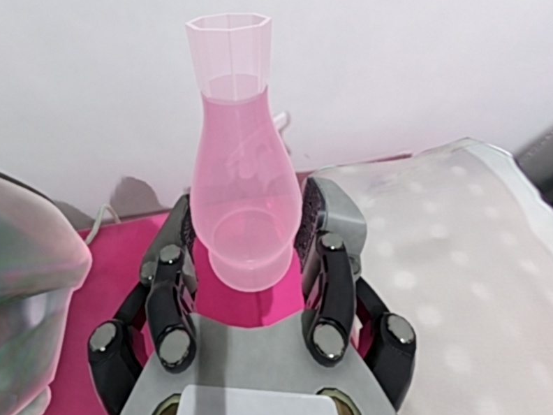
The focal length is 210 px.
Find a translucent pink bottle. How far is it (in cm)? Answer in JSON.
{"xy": [231, 62], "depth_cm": 5.5}
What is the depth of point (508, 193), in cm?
18.9
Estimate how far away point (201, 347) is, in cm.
6.0
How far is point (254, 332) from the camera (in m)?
0.06
